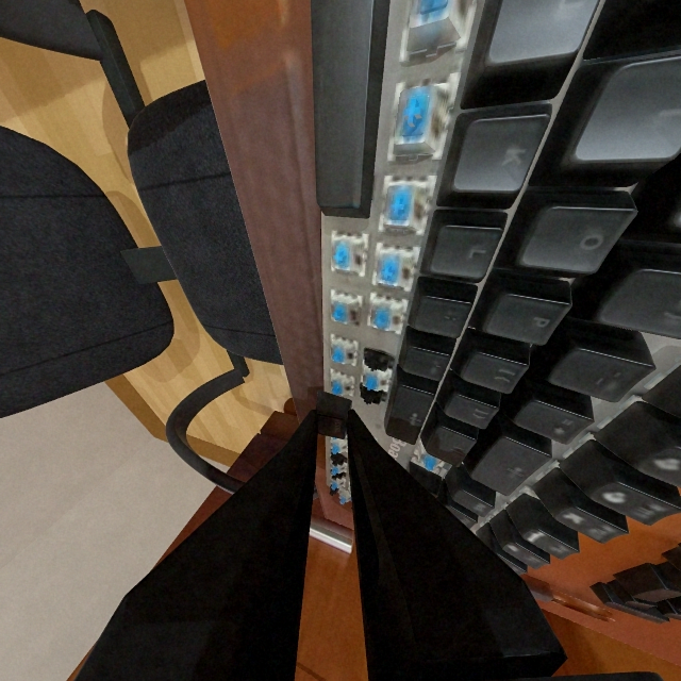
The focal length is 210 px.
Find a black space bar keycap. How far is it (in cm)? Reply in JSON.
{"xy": [362, 52], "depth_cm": 4.7}
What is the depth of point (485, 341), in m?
0.07
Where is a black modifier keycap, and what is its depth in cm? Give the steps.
Position in the image: (338, 405)
Opposite edges: (327, 436), (335, 394)
Size in the image = √((335 − 327)² + (436 − 394)²) = 43 px
Real size ≈ 2.2 cm
Depth = focal length × real size / size in the image = 210 × 2.2 / 43 = 10.7 cm
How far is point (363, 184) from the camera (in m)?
0.06
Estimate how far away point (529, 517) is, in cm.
9.0
